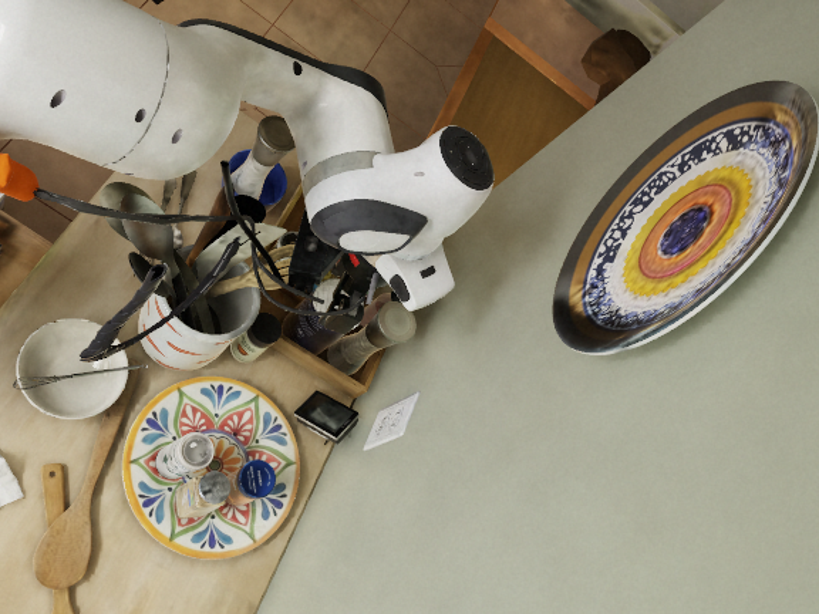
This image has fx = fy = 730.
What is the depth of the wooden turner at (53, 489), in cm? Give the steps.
Physical size ≈ 7.5 cm
Opposite edges: (51, 463), (56, 519)
Size in pixels = sqrt((56 - 51)^2 + (519 - 463)^2) = 56 px
Depth = focal length * physical size / size in pixels = 730 * 7.5 / 56 = 97.8 cm
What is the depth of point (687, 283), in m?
0.589
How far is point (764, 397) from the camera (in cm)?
46.3
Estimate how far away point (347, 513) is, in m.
0.973
